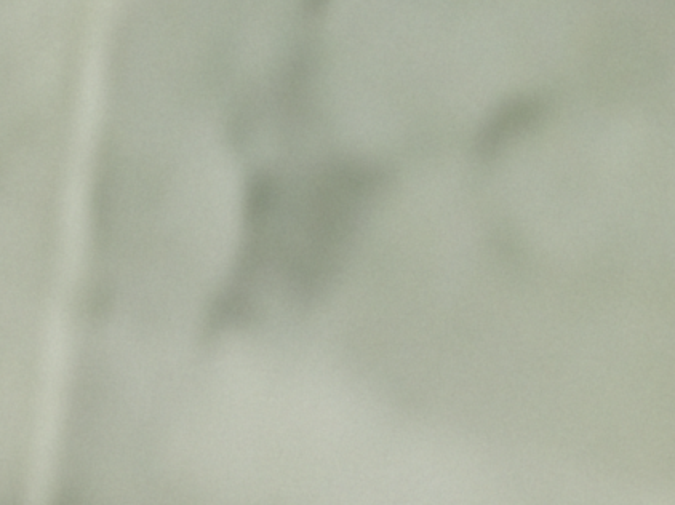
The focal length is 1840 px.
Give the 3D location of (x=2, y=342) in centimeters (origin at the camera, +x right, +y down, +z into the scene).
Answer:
(-4.9, 1.3, 26.7)

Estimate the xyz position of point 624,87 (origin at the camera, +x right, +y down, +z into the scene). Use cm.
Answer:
(3.5, -2.0, 22.8)

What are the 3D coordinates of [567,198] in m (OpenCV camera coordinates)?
(0.029, -0.007, 0.235)

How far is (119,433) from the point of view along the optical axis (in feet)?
0.876

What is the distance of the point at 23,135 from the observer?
0.833ft

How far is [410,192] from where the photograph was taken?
0.241 meters

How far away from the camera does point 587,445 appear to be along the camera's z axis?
0.808 ft

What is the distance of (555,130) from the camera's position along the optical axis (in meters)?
0.232

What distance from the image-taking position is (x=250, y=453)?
10.31 inches

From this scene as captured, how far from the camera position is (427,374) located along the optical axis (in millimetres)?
249

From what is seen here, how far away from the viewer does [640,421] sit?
0.797 feet

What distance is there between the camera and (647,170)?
0.231 metres
